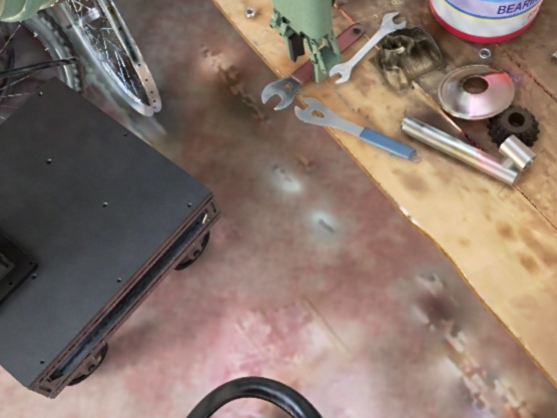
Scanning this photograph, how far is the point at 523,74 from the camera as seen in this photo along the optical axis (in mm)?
1006

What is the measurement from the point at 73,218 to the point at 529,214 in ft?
3.57

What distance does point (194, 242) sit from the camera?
1.72 m

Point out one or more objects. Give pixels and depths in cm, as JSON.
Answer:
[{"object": "metal pipe", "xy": [453, 146], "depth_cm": 94.2}, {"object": "red handled cone wrench", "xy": [296, 80], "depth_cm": 104.0}]

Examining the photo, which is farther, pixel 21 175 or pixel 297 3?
pixel 21 175

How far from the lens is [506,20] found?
985mm

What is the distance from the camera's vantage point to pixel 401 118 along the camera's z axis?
3.273 ft

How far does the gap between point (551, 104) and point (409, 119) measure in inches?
8.37

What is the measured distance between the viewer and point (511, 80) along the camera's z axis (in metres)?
0.98

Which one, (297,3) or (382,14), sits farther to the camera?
(382,14)

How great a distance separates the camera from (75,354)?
161.7 cm

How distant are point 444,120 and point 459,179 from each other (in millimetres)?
97

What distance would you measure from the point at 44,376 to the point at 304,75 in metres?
0.91

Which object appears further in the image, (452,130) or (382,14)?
(382,14)

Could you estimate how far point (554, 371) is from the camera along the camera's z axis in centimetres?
81.9

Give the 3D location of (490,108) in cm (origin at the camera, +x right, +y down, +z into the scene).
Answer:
(29.5, -14.0, 95.5)

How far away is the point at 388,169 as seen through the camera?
965 millimetres

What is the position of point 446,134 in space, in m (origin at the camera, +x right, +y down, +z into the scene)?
(0.232, -0.103, 0.952)
